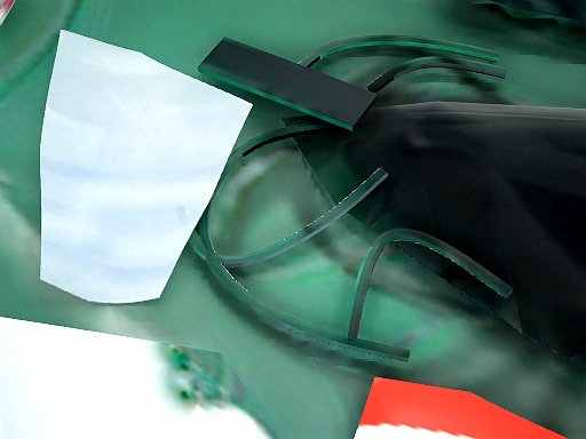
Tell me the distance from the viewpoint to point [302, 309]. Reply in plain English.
Roughly 49.2 cm.
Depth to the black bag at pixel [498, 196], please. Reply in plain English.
The black bag at pixel [498, 196] sits about 48.6 cm away.
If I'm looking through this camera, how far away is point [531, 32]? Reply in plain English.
About 57.7 cm from the camera.
